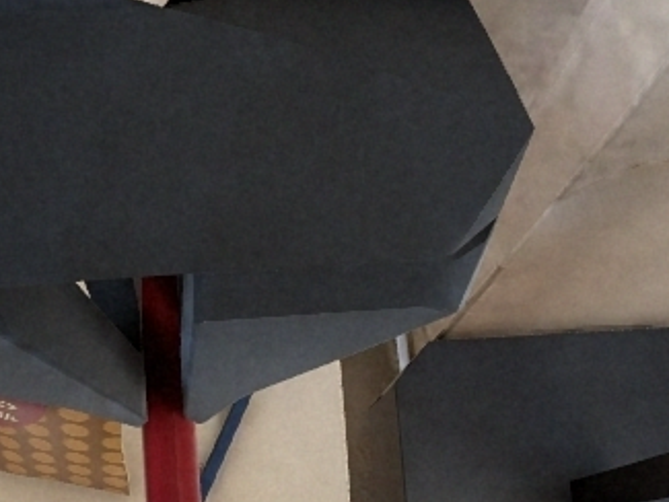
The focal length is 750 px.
The distance from the camera to point (604, 445) is 109.2 cm.
Point (235, 122) and point (604, 445) sit about 117.8 cm from each other.
In this image, point (554, 383) is behind point (458, 161) by roughly 107.9 cm.
In the depth comparison of point (268, 375) and point (235, 122), the closer one is point (235, 122).
Along the camera's viewing axis, point (136, 173) is 3.8 cm out.
The distance from the camera to point (200, 233) is 4.1 cm.
